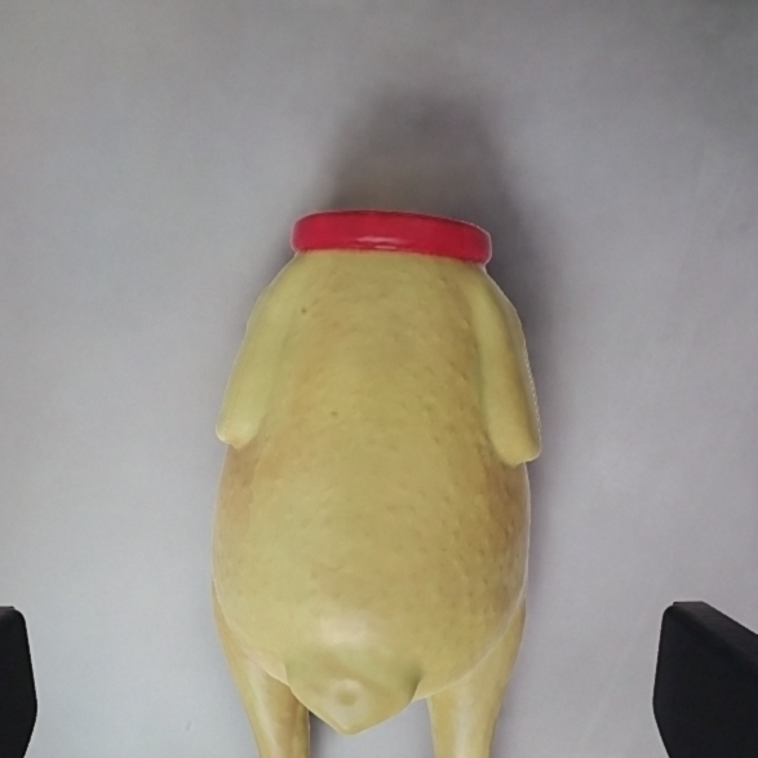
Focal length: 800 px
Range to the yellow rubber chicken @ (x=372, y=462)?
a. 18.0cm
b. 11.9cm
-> a
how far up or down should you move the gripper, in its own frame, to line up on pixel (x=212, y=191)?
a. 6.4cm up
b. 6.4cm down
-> a
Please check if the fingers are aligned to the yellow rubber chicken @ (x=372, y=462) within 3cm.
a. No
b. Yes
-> b
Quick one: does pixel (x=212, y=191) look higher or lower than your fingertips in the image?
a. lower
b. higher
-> b
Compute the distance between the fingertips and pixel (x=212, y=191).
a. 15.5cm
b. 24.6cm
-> a
